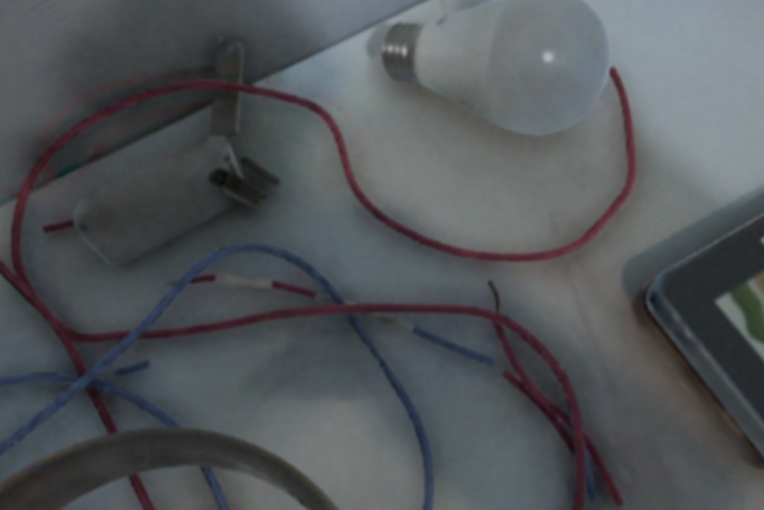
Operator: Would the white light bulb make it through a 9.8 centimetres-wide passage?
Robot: yes
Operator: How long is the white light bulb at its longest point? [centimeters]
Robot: about 7.5 centimetres
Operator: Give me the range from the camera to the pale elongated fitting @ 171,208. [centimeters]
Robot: about 23.6 centimetres
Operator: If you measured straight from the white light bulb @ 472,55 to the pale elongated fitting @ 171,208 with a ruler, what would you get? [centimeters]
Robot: about 13.2 centimetres
